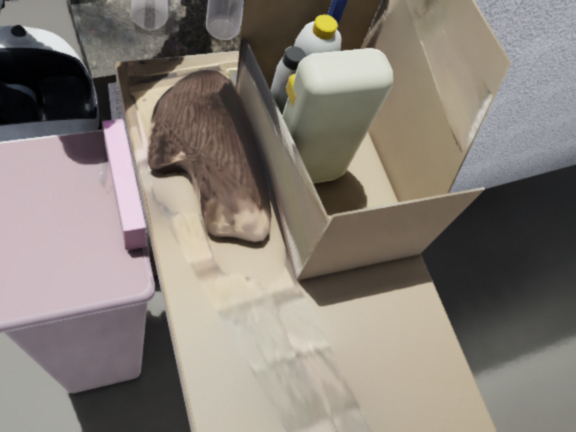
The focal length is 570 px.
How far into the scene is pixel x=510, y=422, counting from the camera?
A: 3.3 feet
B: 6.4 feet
B
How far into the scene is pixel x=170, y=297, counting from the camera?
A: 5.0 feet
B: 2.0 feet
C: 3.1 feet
C
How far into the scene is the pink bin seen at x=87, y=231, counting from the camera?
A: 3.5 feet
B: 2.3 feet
A
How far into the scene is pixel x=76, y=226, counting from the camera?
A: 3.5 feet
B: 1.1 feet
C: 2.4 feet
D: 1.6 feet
A
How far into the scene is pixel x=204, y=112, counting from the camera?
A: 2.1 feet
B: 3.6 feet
B
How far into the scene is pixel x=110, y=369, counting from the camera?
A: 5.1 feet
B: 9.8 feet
A
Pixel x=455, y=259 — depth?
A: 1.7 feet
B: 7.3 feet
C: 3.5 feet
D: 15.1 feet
B
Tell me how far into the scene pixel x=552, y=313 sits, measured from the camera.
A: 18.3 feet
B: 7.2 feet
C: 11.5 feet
B
